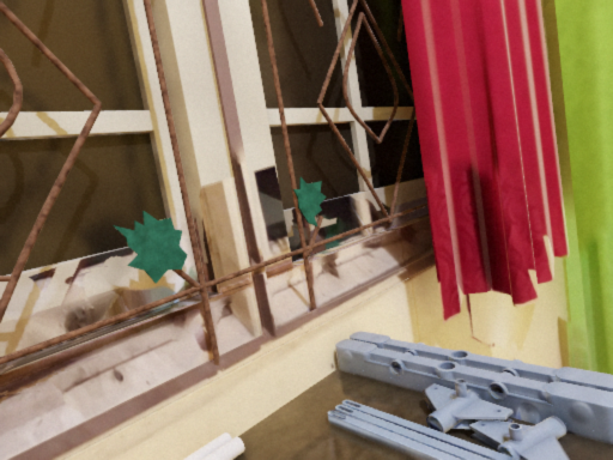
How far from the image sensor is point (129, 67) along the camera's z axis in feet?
2.039

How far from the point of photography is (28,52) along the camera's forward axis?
0.533 metres

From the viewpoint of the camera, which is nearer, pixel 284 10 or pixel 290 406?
pixel 290 406

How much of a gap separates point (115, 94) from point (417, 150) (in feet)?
2.585

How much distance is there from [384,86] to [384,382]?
692mm

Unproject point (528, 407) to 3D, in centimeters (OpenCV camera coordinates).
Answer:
(28.5, 22.8, 56.1)

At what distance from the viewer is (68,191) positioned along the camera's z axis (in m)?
0.562

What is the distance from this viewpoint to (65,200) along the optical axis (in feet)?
1.833

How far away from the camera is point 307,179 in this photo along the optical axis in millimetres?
867

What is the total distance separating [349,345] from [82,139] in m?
0.534

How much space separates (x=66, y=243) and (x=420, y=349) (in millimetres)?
553

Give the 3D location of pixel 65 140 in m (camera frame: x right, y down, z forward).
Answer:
(-0.309, -0.114, 0.560)

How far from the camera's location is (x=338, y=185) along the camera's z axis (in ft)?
3.062

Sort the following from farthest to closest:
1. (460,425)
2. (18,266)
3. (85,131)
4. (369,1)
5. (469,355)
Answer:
(369,1) > (469,355) > (460,425) > (85,131) > (18,266)

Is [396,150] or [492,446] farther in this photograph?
[396,150]

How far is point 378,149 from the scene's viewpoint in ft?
3.411

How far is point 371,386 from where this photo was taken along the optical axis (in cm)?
72.1
